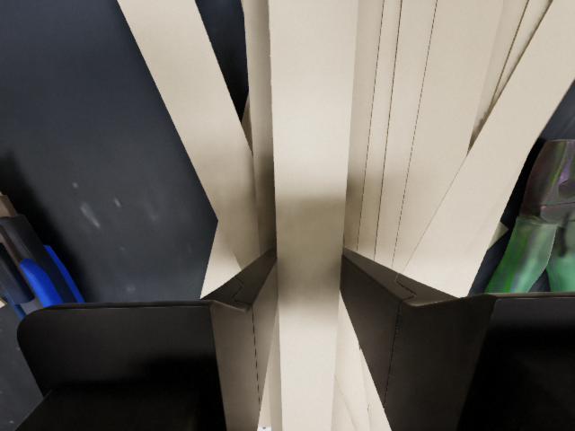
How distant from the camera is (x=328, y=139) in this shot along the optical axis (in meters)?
0.081

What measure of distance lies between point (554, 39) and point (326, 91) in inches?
4.09

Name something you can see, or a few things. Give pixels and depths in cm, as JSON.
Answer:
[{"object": "cardboard strip", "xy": [312, 271], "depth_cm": 9.7}]

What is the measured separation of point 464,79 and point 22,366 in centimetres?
31.0

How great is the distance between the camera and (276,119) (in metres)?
0.079

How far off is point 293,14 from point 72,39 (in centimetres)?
10.2

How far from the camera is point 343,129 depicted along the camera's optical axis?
3.14 inches

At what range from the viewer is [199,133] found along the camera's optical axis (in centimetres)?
9.9

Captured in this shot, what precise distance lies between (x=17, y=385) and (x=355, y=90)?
0.951ft

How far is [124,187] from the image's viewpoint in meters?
0.122

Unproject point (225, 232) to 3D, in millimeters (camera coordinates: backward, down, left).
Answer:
(-113, 8, 30)

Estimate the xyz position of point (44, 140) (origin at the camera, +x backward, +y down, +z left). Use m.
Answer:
(-0.114, -0.037, 0.119)

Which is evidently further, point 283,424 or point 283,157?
point 283,424

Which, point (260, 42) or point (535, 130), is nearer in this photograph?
point (260, 42)

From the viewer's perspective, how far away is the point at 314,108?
7.8cm

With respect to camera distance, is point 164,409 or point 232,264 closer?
point 164,409

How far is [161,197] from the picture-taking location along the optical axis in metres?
0.124

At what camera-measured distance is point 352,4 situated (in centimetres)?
6.9
